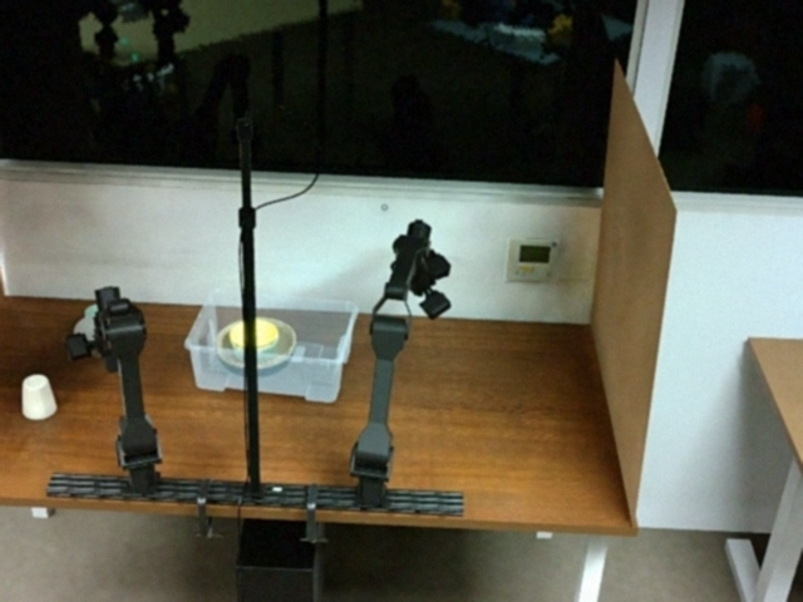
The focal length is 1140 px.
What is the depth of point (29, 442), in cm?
262.5
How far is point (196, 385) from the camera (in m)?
2.834
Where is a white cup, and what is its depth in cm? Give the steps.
Pixel: (35, 401)
Edges: (39, 375), (39, 418)
Apparent size = 418 − 375 = 43 px
Real size ≈ 10.2 cm
Depth = focal length × real size ÷ apparent size = 1140 × 10.2 ÷ 43 = 270.4 cm
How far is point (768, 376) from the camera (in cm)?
297.4
